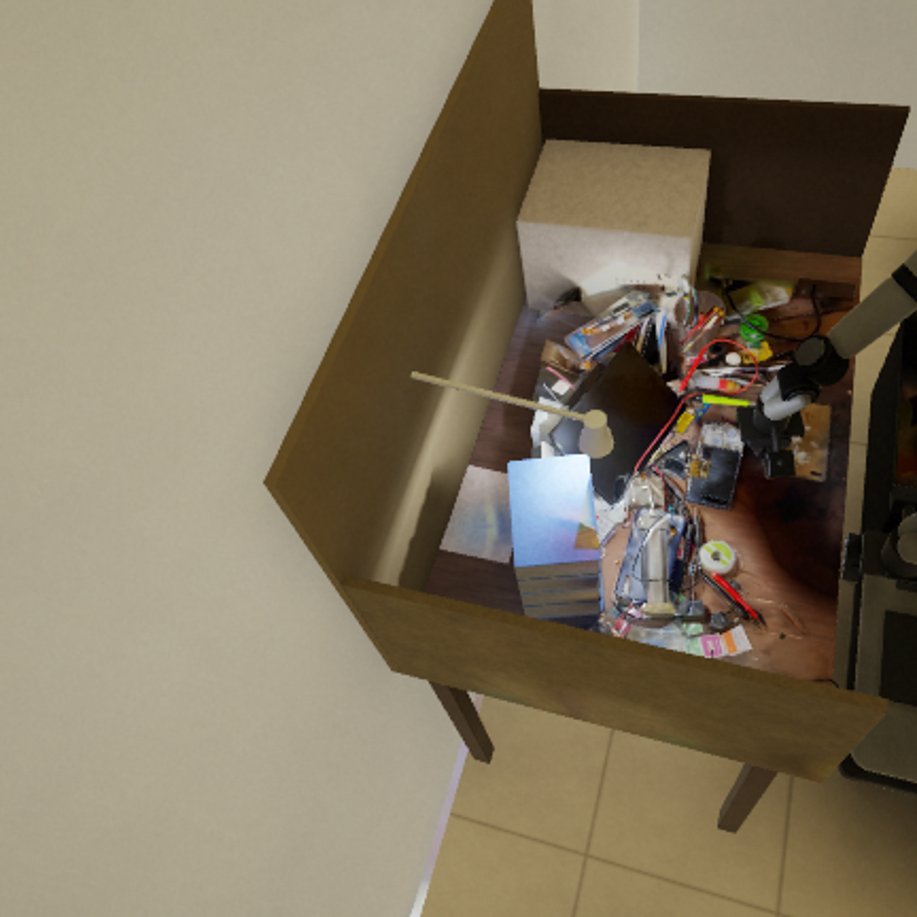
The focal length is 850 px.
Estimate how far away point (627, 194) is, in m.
1.579
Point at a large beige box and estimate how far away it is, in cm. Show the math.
Position in the image: (644, 209)
Endpoints: (515, 221), (702, 240)
Size in pixels = √((702 - 515)² + (240 - 221)²) = 188 px
Physical size ≈ 36.4 cm
Depth = focal length · physical size / size in pixels = 850 · 36.4 / 188 = 164.6 cm
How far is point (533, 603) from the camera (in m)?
1.364
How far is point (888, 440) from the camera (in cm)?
201.5
